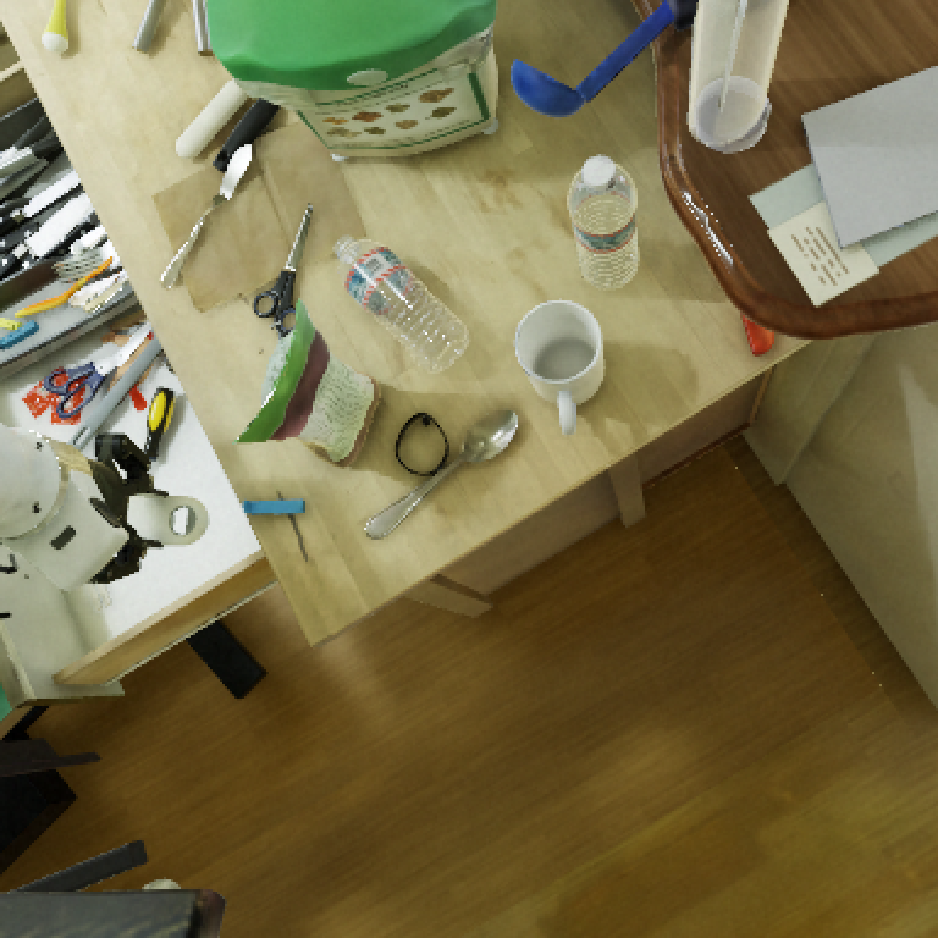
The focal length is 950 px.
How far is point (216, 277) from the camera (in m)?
1.05
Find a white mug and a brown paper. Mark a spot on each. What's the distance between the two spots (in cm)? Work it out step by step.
White mug: pixel (575, 345), depth: about 97.4 cm
Brown paper: pixel (299, 169), depth: about 106.7 cm
Offset across the image: about 37.2 cm
Depth offset = 106.7 - 97.4 = 9.3 cm
Straight-line distance = sqrt(offset across the image^2 + depth offset^2) = sqrt(37.2^2 + 9.3^2) = 38.3 cm
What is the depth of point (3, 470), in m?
0.67
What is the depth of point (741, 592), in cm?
178.7
